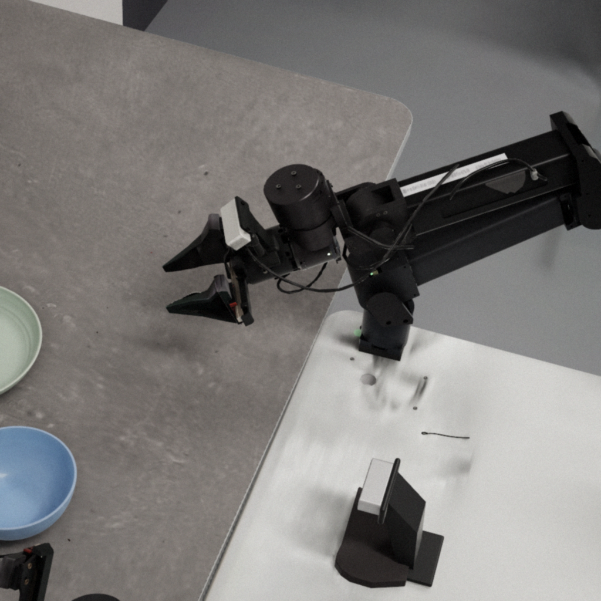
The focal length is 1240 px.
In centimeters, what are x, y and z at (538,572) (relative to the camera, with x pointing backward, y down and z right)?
(-132.9, 29.2, 25.5)

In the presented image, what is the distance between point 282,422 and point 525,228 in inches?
14.20

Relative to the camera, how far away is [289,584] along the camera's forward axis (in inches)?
51.16

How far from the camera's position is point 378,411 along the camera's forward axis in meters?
1.475

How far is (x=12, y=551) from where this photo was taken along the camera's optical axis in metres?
1.305

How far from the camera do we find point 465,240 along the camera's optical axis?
1.419m

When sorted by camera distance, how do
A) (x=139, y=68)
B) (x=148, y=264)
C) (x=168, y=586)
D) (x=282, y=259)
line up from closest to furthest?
1. (x=168, y=586)
2. (x=282, y=259)
3. (x=148, y=264)
4. (x=139, y=68)

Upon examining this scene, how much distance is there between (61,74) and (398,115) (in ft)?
1.703

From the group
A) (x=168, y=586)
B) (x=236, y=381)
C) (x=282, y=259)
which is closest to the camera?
(x=168, y=586)

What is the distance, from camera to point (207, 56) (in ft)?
6.446

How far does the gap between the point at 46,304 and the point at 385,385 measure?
1.435 feet

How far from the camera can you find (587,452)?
4.755 feet

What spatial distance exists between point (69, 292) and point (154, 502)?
34.2 cm

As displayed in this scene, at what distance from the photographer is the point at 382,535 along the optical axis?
1.336 m

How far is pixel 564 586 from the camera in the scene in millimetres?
1318

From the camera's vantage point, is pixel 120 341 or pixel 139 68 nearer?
pixel 120 341

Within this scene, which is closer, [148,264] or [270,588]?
[270,588]

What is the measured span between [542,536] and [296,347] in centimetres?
38.2

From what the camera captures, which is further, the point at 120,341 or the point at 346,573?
the point at 120,341

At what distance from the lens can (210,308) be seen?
1409 millimetres

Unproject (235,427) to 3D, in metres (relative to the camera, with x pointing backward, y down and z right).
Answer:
(-1.446, 0.148, -0.076)

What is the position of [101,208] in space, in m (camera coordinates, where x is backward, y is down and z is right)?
(-1.693, -0.126, -0.272)

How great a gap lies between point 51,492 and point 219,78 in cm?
81.2
